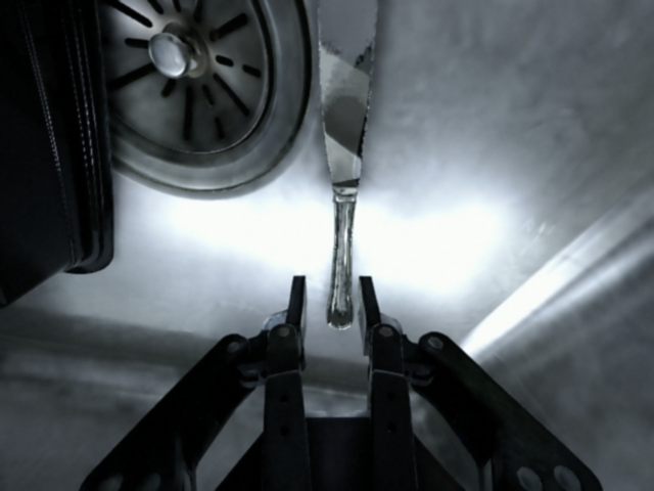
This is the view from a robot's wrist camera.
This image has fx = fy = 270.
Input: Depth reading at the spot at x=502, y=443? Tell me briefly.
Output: I'd say 78mm.
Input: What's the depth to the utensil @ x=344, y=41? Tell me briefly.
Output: It's 95mm away.
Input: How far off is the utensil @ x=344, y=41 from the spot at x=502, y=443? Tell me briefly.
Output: That's roughly 137mm.
